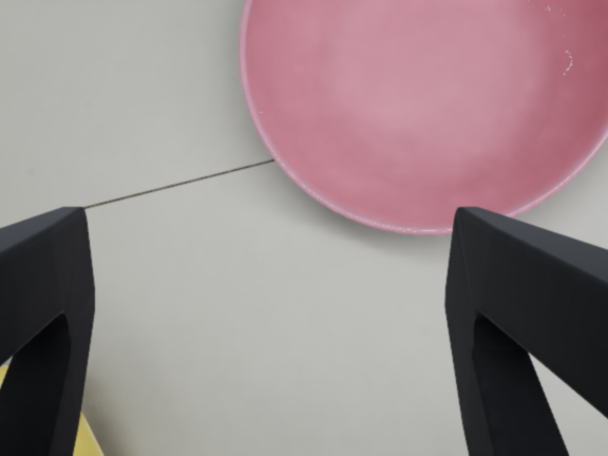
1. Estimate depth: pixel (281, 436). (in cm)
35.0 centimetres.
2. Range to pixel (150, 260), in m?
0.365 metres.
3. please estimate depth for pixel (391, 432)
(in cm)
34.3 centimetres.
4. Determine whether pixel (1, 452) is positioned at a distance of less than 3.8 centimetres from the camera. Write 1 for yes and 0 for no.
0
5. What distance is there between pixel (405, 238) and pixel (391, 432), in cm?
7.5 centimetres.
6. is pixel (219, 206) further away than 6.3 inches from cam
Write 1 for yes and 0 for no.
1
